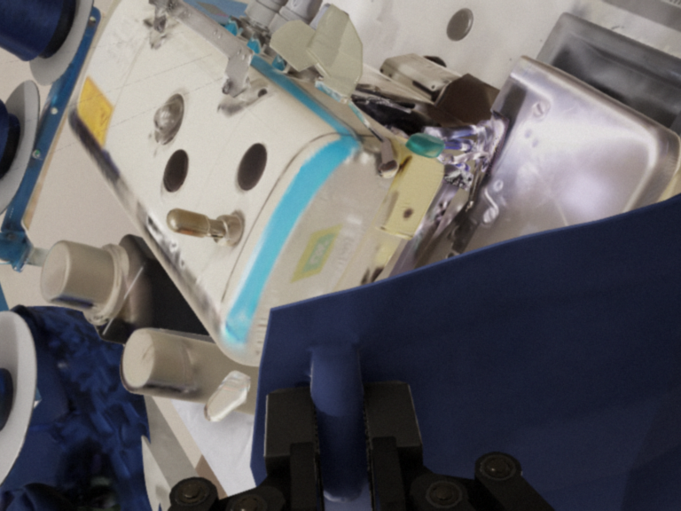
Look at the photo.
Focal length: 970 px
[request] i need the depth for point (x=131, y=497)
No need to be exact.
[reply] ~84 centimetres
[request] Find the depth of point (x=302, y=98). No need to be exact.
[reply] ~48 centimetres
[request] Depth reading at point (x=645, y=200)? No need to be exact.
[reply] ~45 centimetres
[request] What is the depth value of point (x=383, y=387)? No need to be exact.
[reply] ~17 centimetres
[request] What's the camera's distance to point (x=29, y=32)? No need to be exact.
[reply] ~80 centimetres
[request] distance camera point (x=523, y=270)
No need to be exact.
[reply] ~18 centimetres
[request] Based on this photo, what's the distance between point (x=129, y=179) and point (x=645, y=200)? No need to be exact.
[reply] ~29 centimetres
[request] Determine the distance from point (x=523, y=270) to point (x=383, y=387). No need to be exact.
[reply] ~3 centimetres
